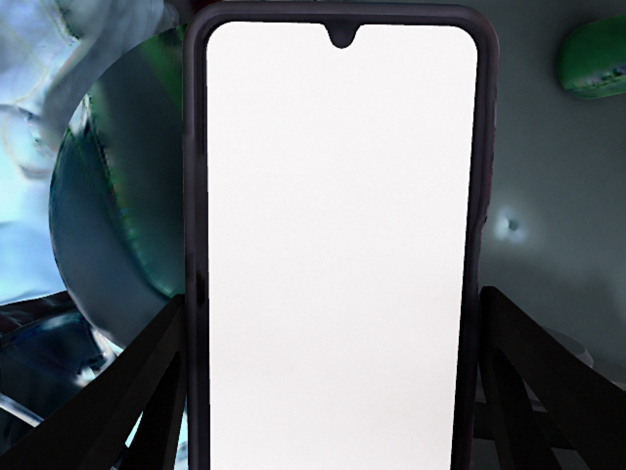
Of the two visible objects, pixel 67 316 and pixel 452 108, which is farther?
pixel 67 316

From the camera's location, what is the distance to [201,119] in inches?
4.58

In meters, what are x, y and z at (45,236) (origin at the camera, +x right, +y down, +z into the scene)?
(-0.142, 0.001, 0.244)

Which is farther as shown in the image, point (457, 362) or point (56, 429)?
point (457, 362)

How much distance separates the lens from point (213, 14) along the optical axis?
4.41 inches

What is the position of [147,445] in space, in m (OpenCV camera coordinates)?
(-0.040, 0.051, 0.111)

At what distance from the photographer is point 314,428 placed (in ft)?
0.417

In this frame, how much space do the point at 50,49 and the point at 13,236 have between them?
3.83 inches

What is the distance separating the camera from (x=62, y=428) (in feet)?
0.260

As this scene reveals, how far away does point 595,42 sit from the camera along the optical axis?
11.19 inches

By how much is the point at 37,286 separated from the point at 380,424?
0.203 meters

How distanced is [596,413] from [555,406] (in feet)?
0.037

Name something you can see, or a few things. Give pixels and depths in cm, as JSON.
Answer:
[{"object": "phone", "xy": [337, 173], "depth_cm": 11.8}]

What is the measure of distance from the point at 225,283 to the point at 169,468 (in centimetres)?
4.7

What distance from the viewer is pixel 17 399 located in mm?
237

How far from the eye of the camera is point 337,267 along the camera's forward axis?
0.397ft

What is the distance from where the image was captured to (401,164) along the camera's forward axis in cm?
11.7

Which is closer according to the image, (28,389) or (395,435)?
(395,435)
